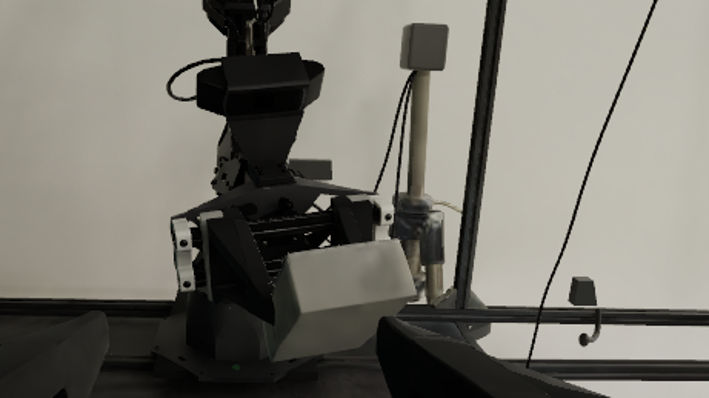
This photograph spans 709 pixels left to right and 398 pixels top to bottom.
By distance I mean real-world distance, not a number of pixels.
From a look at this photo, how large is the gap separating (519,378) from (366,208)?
0.295 m

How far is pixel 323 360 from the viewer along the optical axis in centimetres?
73.7

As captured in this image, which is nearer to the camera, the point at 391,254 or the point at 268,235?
the point at 391,254

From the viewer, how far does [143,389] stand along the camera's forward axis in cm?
65.3

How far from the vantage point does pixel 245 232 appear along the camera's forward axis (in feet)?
1.210

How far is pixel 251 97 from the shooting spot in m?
0.414

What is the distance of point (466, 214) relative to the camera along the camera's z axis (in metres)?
0.898

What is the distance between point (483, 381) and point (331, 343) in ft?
0.831

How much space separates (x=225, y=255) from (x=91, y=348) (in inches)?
8.95

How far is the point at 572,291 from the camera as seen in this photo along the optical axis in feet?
3.164

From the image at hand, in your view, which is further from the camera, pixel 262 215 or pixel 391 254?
pixel 262 215

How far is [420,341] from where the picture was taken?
0.133 metres

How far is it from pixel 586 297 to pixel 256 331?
0.528 meters

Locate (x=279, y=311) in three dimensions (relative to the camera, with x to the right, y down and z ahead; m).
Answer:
(-0.040, 0.059, 0.319)

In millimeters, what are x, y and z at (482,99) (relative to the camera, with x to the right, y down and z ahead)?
(168, -134, 864)

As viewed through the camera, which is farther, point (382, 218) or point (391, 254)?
point (382, 218)

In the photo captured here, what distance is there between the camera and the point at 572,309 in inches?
38.25
